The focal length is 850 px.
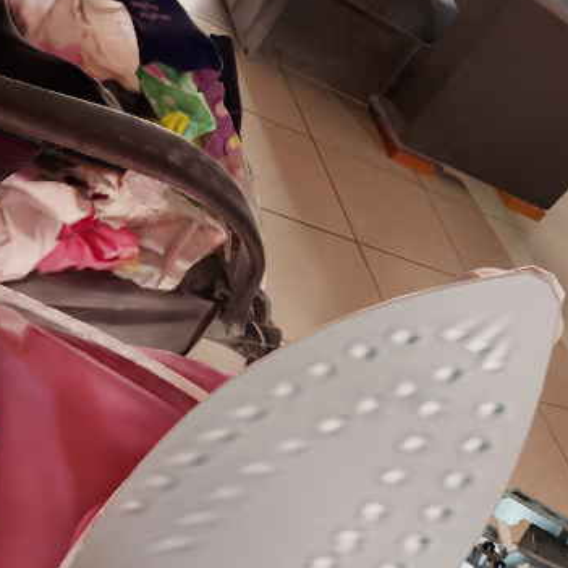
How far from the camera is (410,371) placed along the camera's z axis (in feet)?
0.862

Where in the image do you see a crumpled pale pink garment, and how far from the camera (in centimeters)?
(55, 212), 79.4 centimeters

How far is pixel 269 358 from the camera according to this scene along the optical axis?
0.892 feet

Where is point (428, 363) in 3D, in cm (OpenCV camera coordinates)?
(4.5, 2.5, 26.1)

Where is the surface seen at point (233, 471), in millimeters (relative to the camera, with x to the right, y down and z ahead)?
(-17, 62, 280)

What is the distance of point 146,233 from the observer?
33.91 inches

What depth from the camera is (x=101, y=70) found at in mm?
838

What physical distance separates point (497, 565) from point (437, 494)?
0.078 meters

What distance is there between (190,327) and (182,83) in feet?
0.819

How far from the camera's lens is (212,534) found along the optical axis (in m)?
0.285

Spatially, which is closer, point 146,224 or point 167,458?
point 167,458

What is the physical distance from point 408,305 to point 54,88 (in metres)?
0.544

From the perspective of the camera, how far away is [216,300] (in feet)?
3.011

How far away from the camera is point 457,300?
0.841 ft

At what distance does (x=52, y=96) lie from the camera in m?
0.704

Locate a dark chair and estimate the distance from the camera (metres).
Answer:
(118, 303), 0.852 metres

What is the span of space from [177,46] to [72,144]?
244 millimetres
